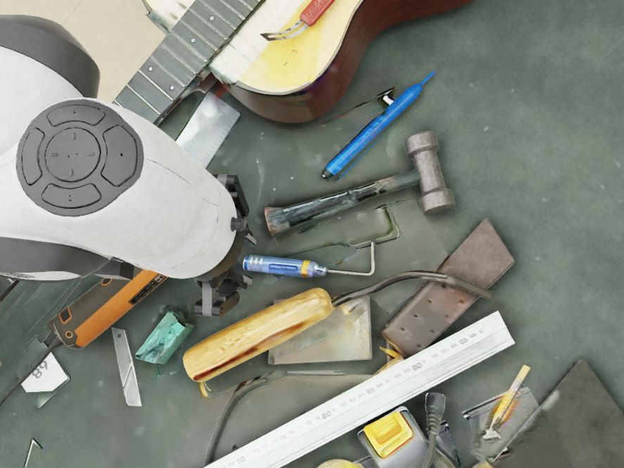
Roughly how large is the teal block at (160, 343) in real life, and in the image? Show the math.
True span ~ 6.3 cm
Edges: (147, 361), (184, 315)
Span in the image = sqrt((184 - 147)**2 + (361 - 315)**2) = 59 px
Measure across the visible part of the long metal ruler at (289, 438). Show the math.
True span ~ 3.6 cm
Edges: (282, 424), (299, 456)
Span in the image = sqrt((299 - 282)**2 + (456 - 424)**2) = 36 px
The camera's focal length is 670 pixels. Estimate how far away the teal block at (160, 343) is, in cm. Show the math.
Depth = focal length * true span / span in the image = 670 * 6.3 / 59 = 71.5 cm
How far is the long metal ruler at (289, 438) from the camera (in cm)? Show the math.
Depth = focal length * true span / span in the image = 670 * 3.6 / 36 = 67.0 cm
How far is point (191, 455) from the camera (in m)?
0.719
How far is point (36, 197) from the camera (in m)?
0.377
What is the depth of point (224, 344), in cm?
67.5
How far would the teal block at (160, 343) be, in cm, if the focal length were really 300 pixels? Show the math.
Depth = focal length * true span / span in the image = 300 * 6.3 / 59 = 32.0 cm
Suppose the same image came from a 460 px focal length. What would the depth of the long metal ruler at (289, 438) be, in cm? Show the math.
Depth = focal length * true span / span in the image = 460 * 3.6 / 36 = 46.0 cm
